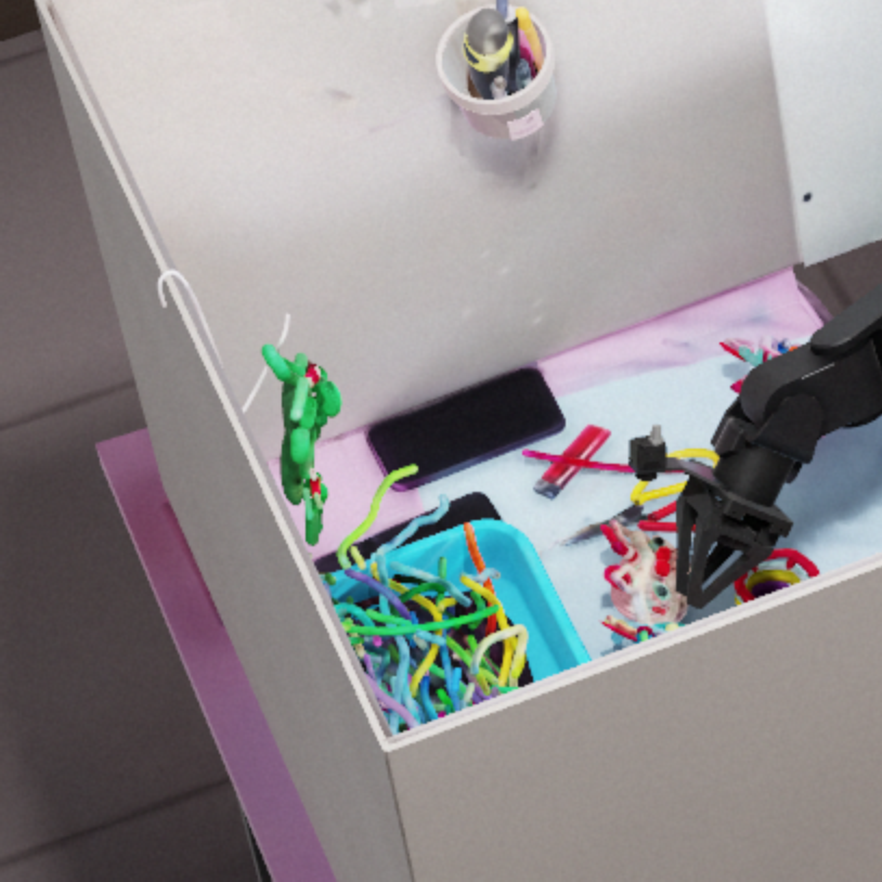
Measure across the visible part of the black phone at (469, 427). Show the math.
Real size ≈ 16.9 cm
Endpoints: (377, 462), (554, 396)
Size in pixels = √((554 - 377)² + (462 - 396)²) = 189 px
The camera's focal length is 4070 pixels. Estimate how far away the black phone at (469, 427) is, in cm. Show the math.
Depth = focal length × real size / size in pixels = 4070 × 16.9 / 189 = 363.9 cm
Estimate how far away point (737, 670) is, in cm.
273.0
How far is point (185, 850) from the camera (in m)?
4.250
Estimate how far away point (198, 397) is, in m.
2.991
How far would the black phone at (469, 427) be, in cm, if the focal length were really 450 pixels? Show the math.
Depth = focal length × real size / size in pixels = 450 × 16.9 / 189 = 40.2 cm
